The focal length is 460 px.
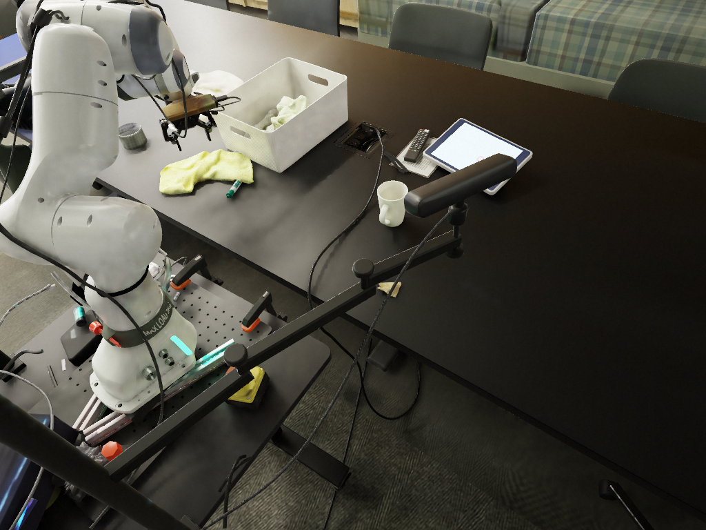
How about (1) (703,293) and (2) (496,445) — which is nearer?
(1) (703,293)

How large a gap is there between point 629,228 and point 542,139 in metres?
0.428

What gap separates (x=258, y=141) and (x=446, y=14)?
49.12 inches

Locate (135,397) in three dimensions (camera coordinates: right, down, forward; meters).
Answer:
(-0.417, 0.253, 0.882)

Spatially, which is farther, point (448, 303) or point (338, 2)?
point (338, 2)

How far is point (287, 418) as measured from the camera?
1.709m

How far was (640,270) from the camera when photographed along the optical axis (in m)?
1.121

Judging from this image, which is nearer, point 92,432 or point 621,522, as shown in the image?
point 92,432

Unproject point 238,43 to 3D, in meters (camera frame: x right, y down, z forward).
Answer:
(-0.536, -1.035, 2.150)

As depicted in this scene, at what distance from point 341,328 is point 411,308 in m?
0.880

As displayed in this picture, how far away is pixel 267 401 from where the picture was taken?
0.931 metres

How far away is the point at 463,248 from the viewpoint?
711 millimetres

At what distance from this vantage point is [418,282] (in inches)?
45.37

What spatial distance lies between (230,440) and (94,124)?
0.599 metres

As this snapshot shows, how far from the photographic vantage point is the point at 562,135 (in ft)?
4.902

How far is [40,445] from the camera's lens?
1.448 ft

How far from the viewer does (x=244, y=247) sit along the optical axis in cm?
128.2
